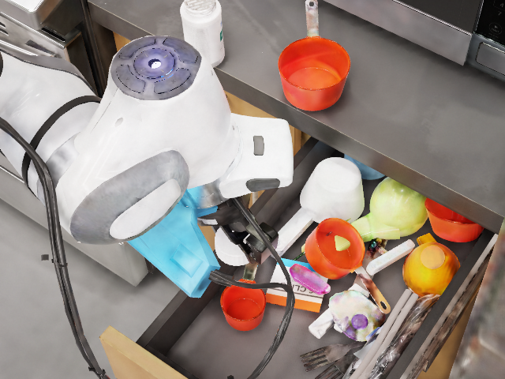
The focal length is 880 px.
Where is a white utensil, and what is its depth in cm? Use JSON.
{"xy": [371, 264], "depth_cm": 111.2}
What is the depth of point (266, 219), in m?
1.174
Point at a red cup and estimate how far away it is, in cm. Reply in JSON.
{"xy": [301, 62], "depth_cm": 117.2}
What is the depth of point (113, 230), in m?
0.710
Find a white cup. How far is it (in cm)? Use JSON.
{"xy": [338, 179], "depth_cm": 116.2}
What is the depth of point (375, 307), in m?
1.111
